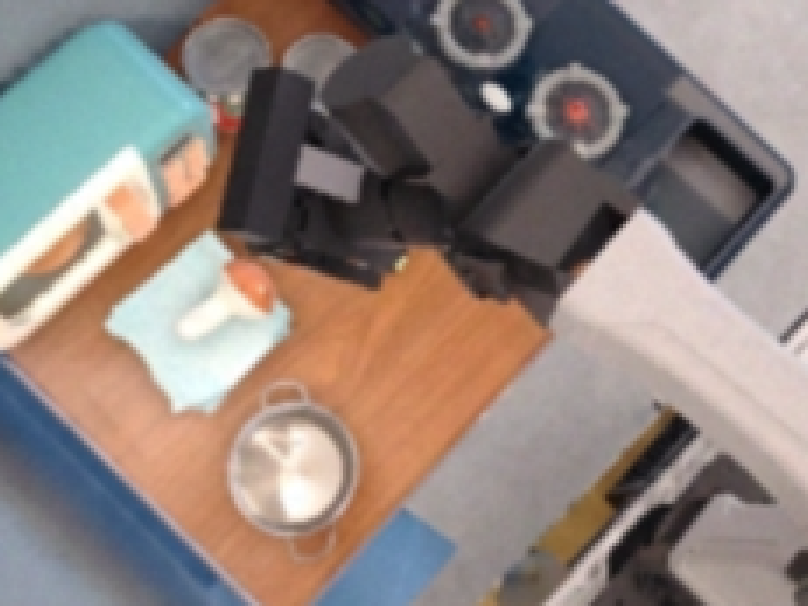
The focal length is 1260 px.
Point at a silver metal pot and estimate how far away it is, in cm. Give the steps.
Location: (302, 471)
Endpoints: (252, 525), (339, 420)
Apparent span = sqrt((339 - 252)^2 + (525 - 420)^2) = 136 px
Actual span: about 10.0 cm
Depth = focal length * actual span / apparent span = 1260 * 10.0 / 136 = 92.6 cm
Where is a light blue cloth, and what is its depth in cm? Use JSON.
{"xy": [250, 341], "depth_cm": 99.9}
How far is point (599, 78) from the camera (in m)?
1.066
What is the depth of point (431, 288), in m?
1.048
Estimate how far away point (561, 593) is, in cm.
99.6
